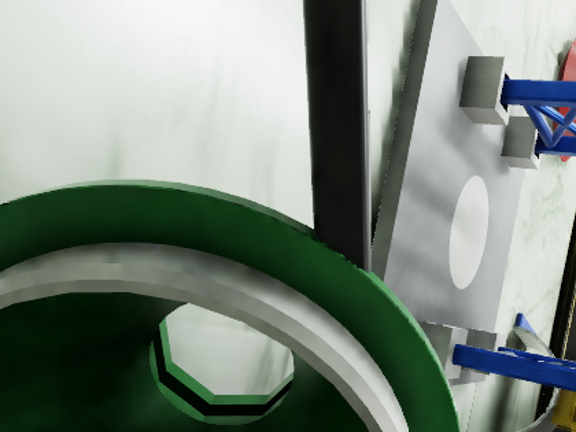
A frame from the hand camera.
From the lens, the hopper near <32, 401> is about 15.7 centimetres away.
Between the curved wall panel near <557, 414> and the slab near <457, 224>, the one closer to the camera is the slab.
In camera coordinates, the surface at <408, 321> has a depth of 11.5 centimetres.
